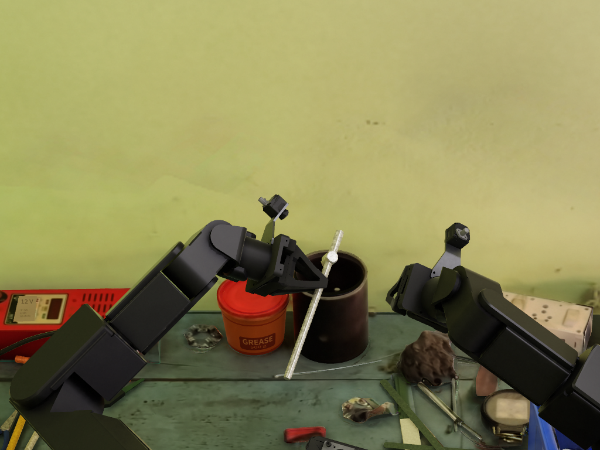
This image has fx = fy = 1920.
How far back from the lens is the orange grease tub at (239,337)?
Answer: It's 3.11 metres away.
Please tell me the depth of the spot at pixel (160,292) as seen from the camera.
Answer: Its depth is about 2.68 metres.
Looking at this photo, what's the depth of the spot at pixel (204,246)?
Answer: Estimated at 2.70 metres.
What depth would a depth sensor at the camera report for the spot at pixel (396,397)?
Answer: Close to 3.02 metres.
does the spot at pixel (597,442) sit further than 4 metres away from the lens
Answer: No
How far into the scene is the spot at pixel (130,330), counting from the camera?
Answer: About 2.67 metres.
Distance of the spot at pixel (589,426) from the lens?
Answer: Around 2.42 metres.
